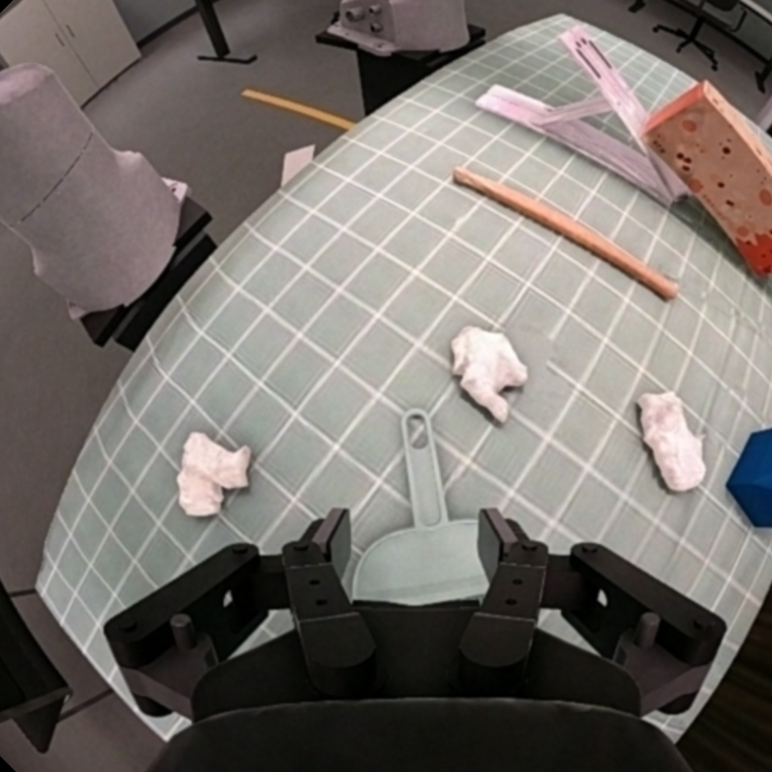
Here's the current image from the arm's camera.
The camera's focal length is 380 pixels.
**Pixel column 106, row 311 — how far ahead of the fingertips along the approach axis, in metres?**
0.139 metres.

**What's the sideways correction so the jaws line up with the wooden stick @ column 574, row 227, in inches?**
5.4 inches right.

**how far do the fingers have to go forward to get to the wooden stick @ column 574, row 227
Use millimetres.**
148 millimetres.

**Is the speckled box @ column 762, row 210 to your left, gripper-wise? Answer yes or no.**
No.

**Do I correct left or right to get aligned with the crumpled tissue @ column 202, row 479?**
Left.

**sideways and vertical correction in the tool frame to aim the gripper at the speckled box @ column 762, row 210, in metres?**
0.341 metres right, 0.228 metres up.

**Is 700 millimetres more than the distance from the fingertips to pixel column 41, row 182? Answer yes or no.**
Yes.

